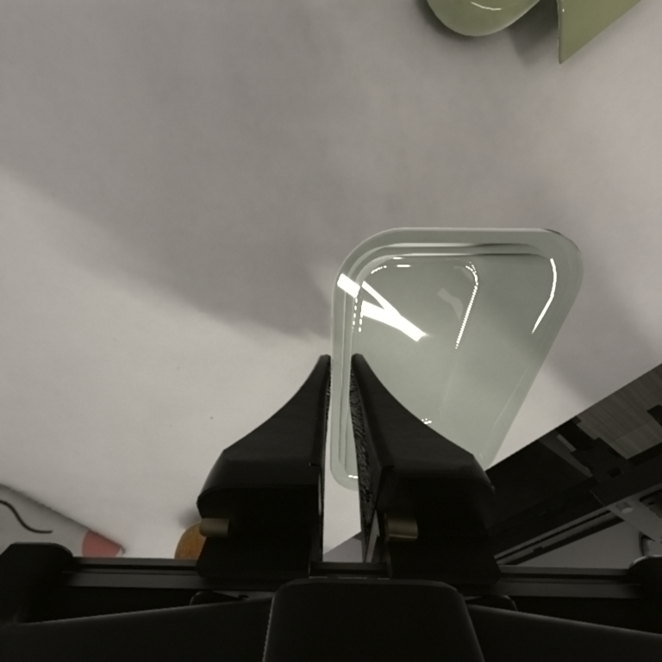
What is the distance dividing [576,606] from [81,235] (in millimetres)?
217

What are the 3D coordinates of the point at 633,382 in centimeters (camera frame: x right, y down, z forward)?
(148.5, 25.2, 112.3)

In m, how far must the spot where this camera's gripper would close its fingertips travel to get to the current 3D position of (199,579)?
0.083

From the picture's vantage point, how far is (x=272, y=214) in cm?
11.3

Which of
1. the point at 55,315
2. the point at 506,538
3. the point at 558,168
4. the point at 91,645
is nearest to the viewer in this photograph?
the point at 91,645

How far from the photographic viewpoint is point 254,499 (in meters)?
0.044

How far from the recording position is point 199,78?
0.299 ft

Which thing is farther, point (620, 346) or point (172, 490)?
point (172, 490)

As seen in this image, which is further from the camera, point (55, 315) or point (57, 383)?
point (57, 383)

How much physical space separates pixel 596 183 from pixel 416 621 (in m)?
0.176

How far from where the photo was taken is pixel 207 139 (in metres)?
0.100

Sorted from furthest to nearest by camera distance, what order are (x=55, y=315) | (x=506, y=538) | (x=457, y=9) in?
(x=506, y=538), (x=55, y=315), (x=457, y=9)

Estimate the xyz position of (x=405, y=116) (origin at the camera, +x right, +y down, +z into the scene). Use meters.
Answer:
(0.032, -0.091, 0.097)

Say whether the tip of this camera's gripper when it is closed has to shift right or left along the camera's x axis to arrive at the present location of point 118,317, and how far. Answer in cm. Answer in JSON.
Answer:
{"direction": "left", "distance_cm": 13.2}

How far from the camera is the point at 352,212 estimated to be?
0.370 ft

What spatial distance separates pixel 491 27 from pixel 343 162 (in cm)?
6.2

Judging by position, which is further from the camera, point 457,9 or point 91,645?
point 457,9

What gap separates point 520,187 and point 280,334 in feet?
0.475

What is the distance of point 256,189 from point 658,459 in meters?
0.358

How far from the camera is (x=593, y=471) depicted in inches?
8.39

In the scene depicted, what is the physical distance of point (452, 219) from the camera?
0.376ft

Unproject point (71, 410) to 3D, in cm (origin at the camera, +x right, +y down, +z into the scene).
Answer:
(-19.2, 5.9, 16.9)

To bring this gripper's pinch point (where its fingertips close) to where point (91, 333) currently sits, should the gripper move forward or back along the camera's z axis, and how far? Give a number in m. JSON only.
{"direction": "forward", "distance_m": 0.024}

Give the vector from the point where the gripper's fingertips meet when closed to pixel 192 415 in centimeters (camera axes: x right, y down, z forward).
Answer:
(-10.9, 4.4, 5.5)

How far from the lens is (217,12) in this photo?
8.3 centimetres

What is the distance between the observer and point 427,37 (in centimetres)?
8.7

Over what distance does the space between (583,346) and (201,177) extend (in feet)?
0.796
